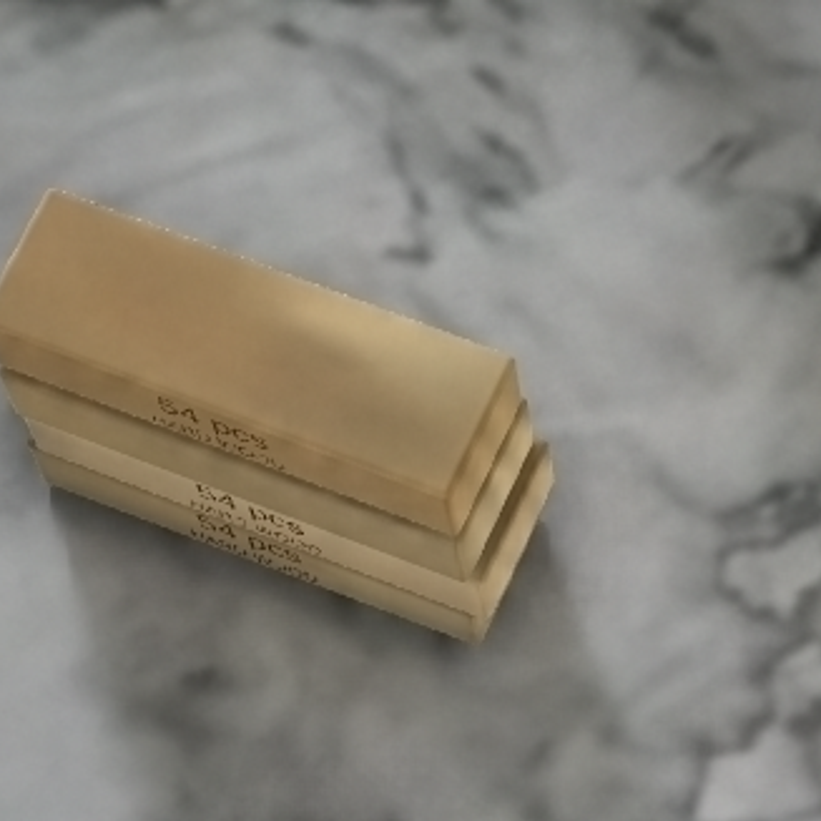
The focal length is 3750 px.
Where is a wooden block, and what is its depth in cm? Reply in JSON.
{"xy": [119, 337], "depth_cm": 52.5}
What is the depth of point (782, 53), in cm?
60.2
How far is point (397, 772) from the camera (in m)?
0.56
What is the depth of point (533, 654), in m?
0.57
